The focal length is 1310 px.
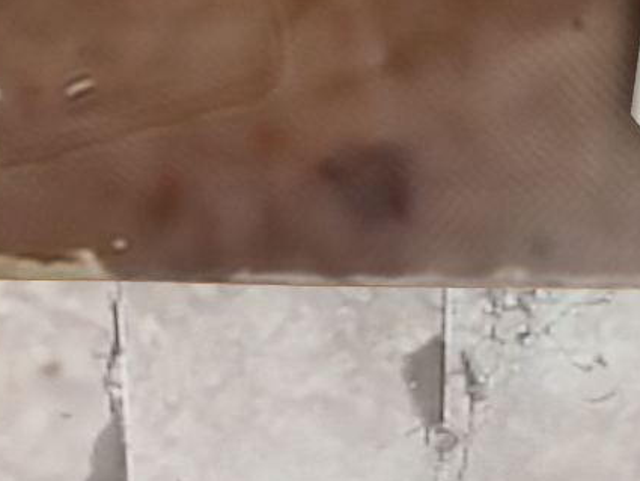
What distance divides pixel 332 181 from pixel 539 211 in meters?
0.054

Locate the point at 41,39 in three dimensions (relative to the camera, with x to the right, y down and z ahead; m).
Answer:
(-0.069, -0.050, 0.333)

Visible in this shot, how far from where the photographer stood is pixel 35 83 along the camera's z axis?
33.6 cm

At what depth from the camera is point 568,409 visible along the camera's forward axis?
1.246m

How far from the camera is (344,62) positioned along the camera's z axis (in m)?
0.328

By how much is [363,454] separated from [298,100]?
0.973 m

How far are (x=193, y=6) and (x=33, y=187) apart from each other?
0.207 ft

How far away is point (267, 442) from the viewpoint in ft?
4.185

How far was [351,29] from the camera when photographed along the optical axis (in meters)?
0.326

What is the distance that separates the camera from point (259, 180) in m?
0.339

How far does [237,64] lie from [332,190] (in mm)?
40

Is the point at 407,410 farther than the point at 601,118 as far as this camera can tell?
Yes

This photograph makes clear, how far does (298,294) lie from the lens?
1230 millimetres

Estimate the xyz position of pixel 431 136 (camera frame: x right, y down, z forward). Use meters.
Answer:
(0.028, -0.026, 0.332)

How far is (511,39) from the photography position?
324 mm

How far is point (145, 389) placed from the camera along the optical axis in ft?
4.157

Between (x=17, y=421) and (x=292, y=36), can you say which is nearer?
(x=292, y=36)

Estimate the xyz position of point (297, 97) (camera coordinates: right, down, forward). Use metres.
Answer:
(-0.006, -0.036, 0.332)

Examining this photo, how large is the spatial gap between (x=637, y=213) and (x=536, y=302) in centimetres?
89.4

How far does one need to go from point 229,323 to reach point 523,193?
0.922 metres
